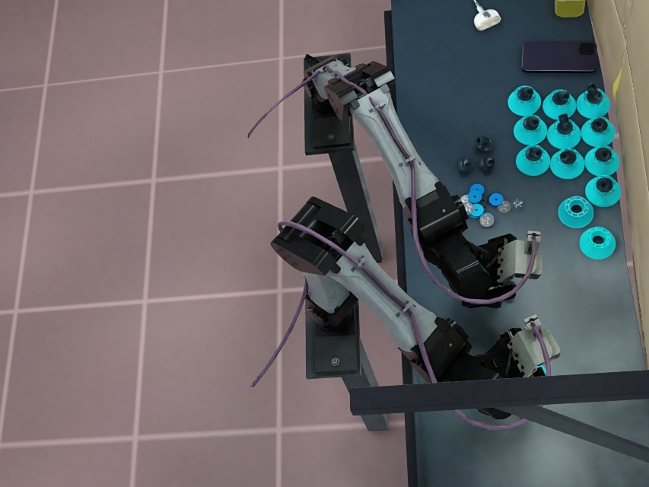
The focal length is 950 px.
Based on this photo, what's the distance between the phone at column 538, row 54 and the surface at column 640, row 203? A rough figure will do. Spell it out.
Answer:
Forty-two centimetres
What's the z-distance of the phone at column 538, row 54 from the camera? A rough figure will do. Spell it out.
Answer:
One hundred eighty-nine centimetres
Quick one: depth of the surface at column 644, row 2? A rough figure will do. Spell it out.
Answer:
One hundred fifty-one centimetres
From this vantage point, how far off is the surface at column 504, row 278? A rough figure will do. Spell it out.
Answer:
One hundred fifty-one centimetres
